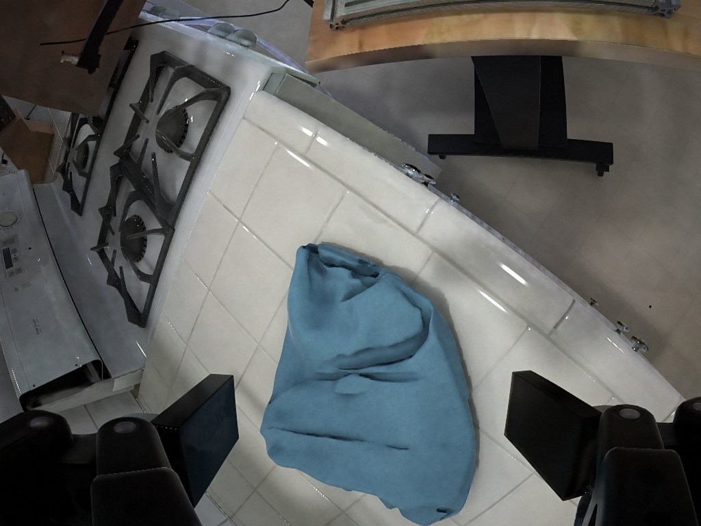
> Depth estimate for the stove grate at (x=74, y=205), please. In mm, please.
719 mm.
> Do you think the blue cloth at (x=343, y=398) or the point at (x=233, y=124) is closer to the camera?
The blue cloth at (x=343, y=398).
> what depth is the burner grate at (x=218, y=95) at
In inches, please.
18 in.
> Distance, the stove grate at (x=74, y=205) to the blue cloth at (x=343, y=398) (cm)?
85 cm.
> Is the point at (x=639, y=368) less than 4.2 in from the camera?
No.
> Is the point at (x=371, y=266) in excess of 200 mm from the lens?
Yes.
